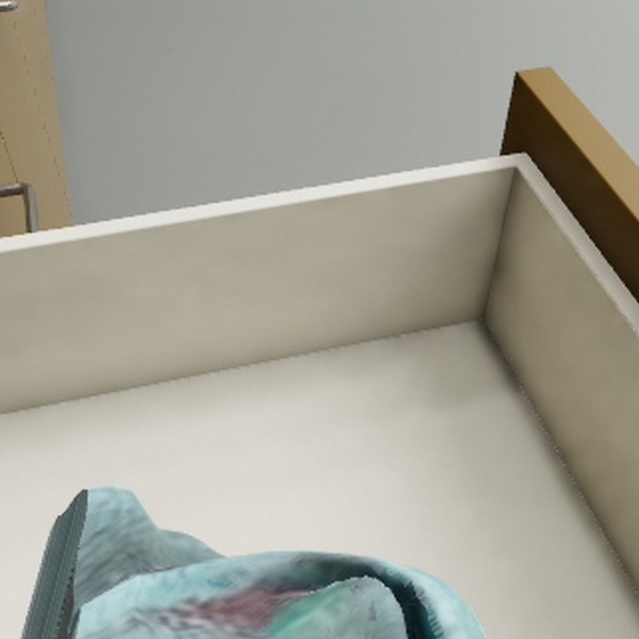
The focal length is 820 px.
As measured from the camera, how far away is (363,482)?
391 millimetres

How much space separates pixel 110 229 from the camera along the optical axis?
1.204ft

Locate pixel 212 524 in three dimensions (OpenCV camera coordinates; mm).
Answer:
(-51, 96, 374)

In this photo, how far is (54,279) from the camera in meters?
0.374

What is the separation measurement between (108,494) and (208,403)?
29.5 cm

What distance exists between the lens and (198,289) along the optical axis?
0.400 m

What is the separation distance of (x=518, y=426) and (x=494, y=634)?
0.116m

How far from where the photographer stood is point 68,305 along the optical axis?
38.6 centimetres

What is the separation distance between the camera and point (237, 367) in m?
0.444

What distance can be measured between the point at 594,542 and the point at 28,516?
0.866 feet

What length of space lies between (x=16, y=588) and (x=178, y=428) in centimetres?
10.9

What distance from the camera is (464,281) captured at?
1.462ft

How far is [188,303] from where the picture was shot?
40.4 cm

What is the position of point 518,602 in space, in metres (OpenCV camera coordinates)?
(0.087, 0.123, 0.345)

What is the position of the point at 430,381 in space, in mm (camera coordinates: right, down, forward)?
(59, 34, 438)

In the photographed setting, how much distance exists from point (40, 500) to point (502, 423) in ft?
0.762

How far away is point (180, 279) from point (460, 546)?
7.13 inches

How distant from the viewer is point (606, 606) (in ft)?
1.126
